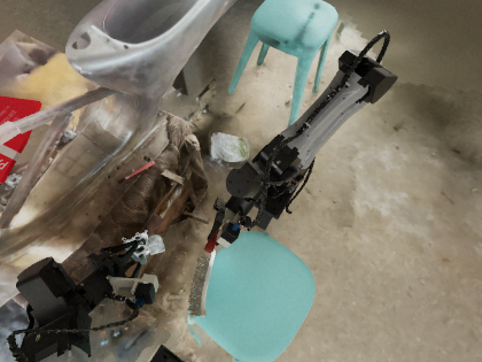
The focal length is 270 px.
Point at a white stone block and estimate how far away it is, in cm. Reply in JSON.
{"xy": [232, 152], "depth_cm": 128.8}
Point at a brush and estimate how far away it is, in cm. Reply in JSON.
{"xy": [203, 279], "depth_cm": 62.9}
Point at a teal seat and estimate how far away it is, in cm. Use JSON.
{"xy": [293, 28], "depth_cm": 112.5}
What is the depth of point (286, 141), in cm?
51.5
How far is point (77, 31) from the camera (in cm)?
52.2
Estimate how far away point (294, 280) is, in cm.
73.6
